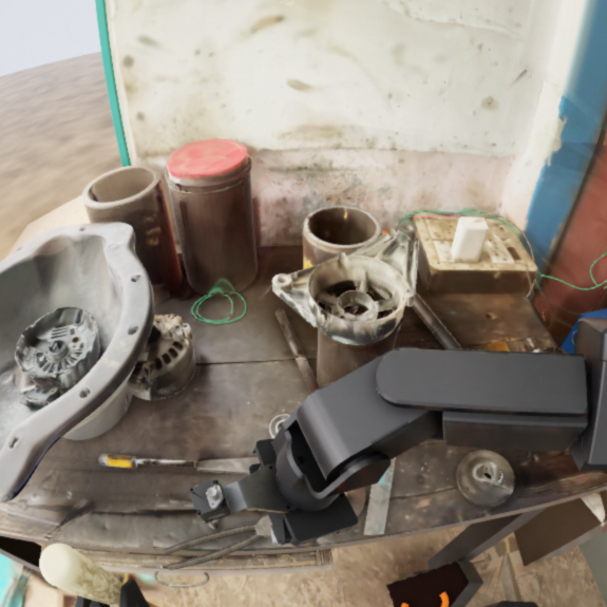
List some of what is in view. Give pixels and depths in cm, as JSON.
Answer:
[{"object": "yellow handled scraper", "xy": [235, 469], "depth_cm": 48.3}, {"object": "grey alternator housing", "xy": [302, 291], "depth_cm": 47.5}, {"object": "large grey metal container", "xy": [4, 437], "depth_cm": 38.5}]

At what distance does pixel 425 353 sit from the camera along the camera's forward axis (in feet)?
0.940

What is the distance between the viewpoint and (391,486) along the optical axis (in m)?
0.467

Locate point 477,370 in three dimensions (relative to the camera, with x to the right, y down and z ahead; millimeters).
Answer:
(116, 45, 266)

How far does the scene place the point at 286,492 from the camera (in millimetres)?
332

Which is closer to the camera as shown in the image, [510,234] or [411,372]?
[411,372]

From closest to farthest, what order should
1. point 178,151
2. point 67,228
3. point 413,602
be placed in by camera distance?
1. point 67,228
2. point 178,151
3. point 413,602

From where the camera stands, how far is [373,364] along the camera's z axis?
0.308 meters

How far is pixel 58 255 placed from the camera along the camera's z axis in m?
0.551

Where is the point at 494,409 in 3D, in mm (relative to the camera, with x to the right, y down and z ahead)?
(122, 68, 248)

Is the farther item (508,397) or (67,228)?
(67,228)

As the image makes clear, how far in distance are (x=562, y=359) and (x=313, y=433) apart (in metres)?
0.184

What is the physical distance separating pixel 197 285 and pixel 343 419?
47.0 cm

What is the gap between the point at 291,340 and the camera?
0.617 m

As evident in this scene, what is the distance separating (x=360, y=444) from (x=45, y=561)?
0.674 feet

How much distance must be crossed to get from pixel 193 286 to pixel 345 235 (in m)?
0.269

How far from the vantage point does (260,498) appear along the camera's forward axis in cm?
32.4

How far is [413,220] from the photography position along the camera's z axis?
77.4 cm
